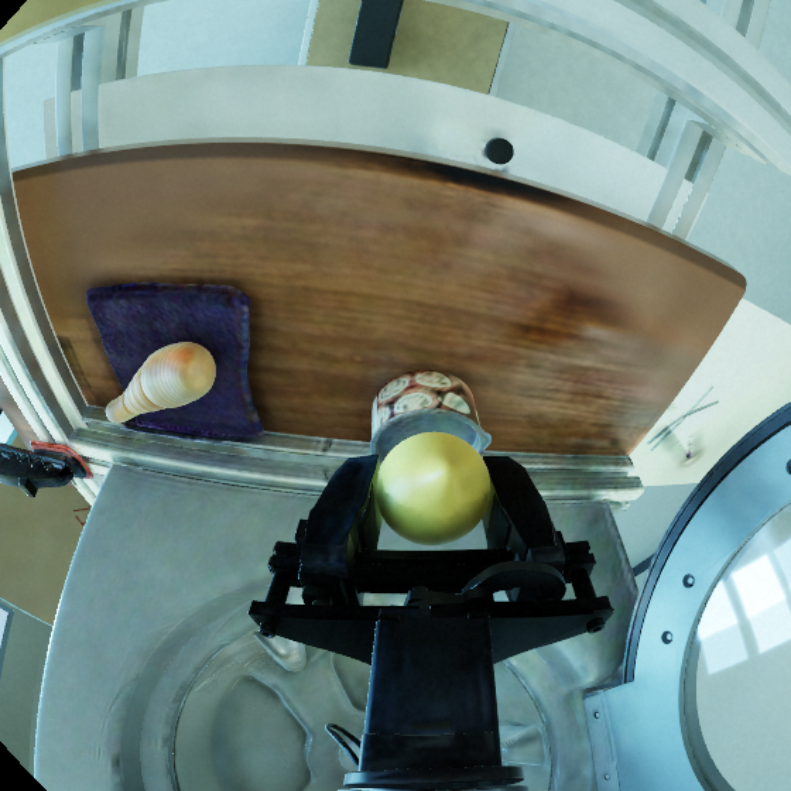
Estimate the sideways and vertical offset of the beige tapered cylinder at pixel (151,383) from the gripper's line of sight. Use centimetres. Left by 13.7 centimeters, up by 2.9 centimeters
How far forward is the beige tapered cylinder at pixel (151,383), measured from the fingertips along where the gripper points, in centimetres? Around 2.6 centimeters
